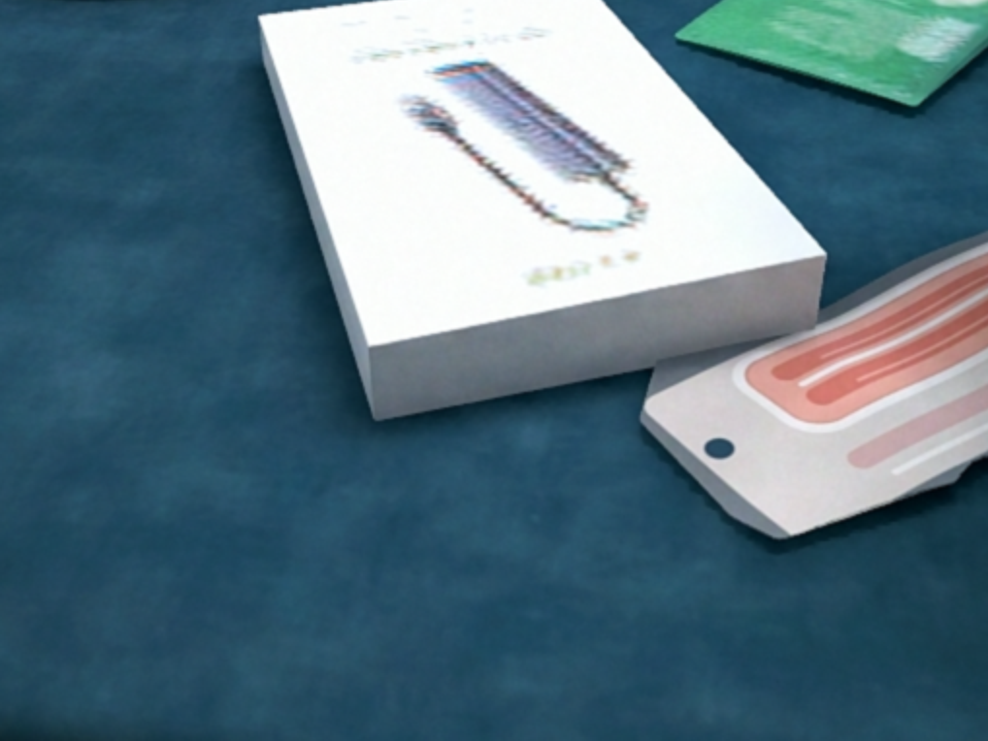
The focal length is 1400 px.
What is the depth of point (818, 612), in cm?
27.1
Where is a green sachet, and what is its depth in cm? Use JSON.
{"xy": [944, 18], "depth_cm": 46.4}
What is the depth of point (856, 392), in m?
0.31
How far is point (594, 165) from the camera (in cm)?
36.6
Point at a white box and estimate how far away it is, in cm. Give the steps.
Position in the image: (511, 111)
Edges: (312, 219), (723, 139)
Span in the image = √((723 - 312)² + (219 - 139)²) = 419 px
Actual span ≈ 11.1 cm
Distance from the camera = focal length · actual span / span in the image = 1400 · 11.1 / 419 = 37.1 cm
